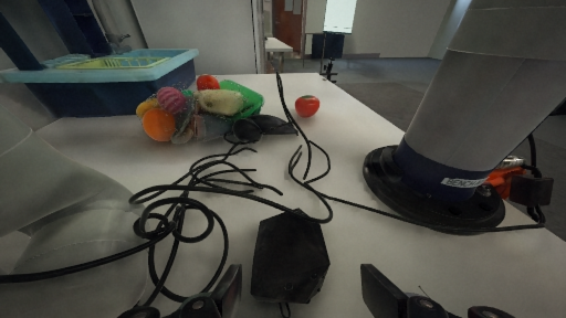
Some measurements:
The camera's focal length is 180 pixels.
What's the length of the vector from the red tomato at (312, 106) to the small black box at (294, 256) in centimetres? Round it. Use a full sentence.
The red tomato at (312, 106) and the small black box at (294, 256) sit about 34 centimeters from each other.

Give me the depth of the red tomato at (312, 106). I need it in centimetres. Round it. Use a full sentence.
The red tomato at (312, 106) lies at roughly 41 centimeters from the camera.

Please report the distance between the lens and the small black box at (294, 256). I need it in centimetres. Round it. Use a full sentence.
Measured from the camera, the small black box at (294, 256) is 13 centimeters away.

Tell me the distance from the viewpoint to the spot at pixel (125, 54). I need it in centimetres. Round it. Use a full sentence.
The estimated depth of the spot at pixel (125, 54) from the camera is 56 centimeters.

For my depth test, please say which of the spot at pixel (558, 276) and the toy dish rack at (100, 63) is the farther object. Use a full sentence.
Between the toy dish rack at (100, 63) and the spot at pixel (558, 276), the one that lies farther from the camera is the toy dish rack at (100, 63).

